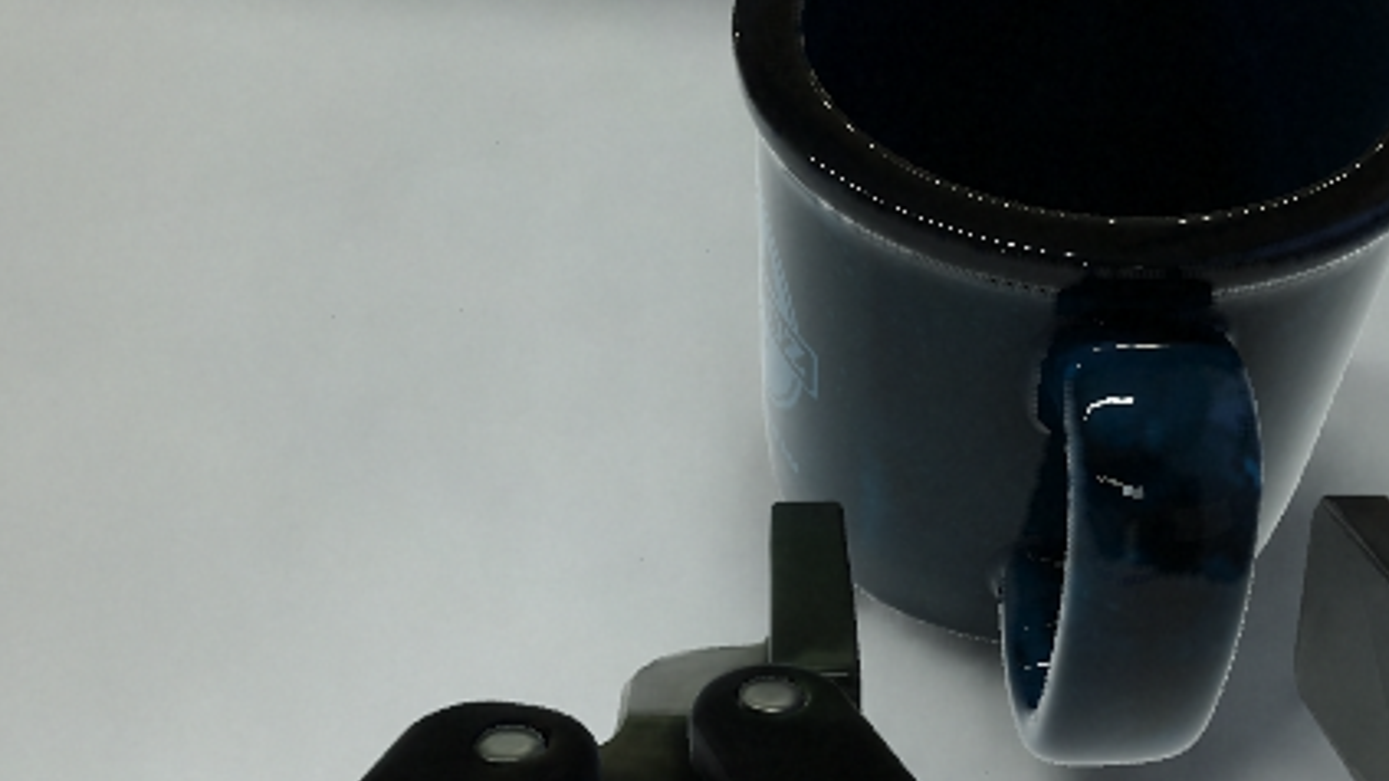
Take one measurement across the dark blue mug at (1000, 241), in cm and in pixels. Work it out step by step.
Physical size ≈ 9.4 cm
Edges: (755, 133), (1336, 391)
Size in the image = sqrt((1336 - 755)^2 + (391 - 133)^2) = 636 px
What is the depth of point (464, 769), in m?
0.112
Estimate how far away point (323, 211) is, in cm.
34.9
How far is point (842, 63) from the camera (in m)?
0.270
